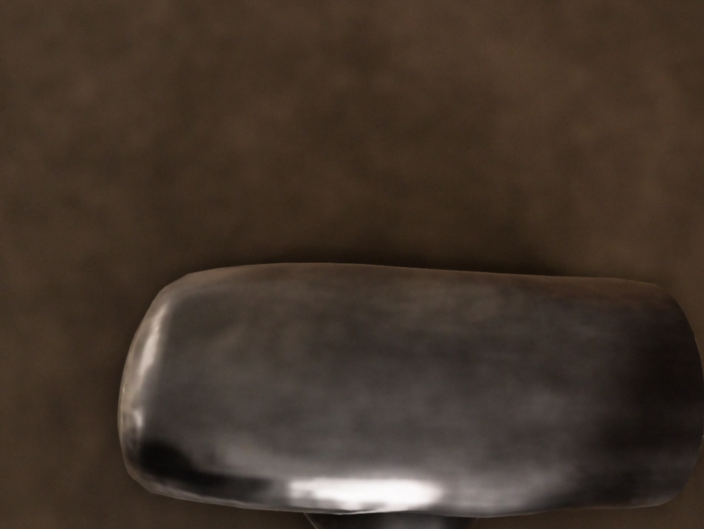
The camera is separated from point (540,471) by 70 mm.
Along the camera's viewing axis, the steel hammer @ (361,401) is 69 mm out.
Point (312,338) has a depth from the camera of 71 mm.
The depth at point (573,306) is 74 mm.
